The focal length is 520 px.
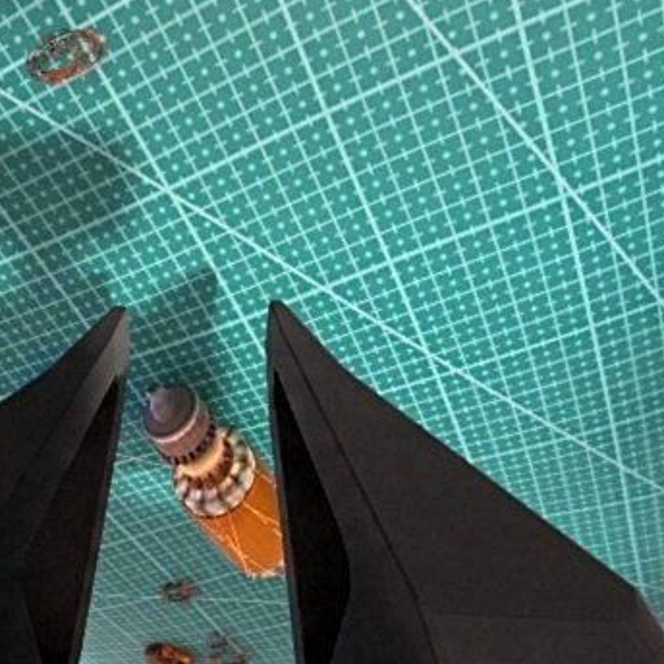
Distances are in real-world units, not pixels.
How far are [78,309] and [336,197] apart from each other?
95 mm

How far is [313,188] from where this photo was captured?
0.152 metres

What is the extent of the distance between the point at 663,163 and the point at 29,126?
0.181 m

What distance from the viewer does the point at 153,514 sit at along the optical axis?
25.1 centimetres

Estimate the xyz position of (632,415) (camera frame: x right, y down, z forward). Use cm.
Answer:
(9.9, 2.1, 23.9)

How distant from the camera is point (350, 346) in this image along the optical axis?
0.632 ft

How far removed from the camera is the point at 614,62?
0.473 feet

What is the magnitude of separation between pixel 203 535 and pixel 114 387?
0.185 metres

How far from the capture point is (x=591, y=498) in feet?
0.899

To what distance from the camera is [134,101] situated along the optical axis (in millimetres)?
123

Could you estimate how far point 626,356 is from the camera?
0.712 ft

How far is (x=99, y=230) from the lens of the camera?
14.7 centimetres

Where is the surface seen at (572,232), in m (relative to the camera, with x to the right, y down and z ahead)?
(0.067, -0.035, 0.178)
